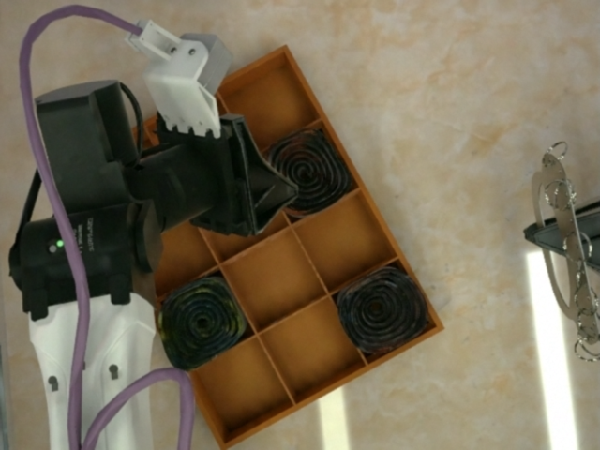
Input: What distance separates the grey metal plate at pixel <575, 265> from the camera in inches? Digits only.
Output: 20.7
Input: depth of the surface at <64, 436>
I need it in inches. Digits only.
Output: 15.1
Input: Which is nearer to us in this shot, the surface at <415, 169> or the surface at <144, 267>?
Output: surface at <144, 267>
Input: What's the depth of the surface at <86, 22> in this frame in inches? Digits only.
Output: 31.6
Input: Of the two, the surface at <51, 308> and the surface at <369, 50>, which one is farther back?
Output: surface at <369, 50>
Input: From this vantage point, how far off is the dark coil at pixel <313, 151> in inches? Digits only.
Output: 28.4
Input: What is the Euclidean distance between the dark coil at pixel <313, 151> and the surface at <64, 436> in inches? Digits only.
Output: 16.3
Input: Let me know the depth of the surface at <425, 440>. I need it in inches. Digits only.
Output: 30.3
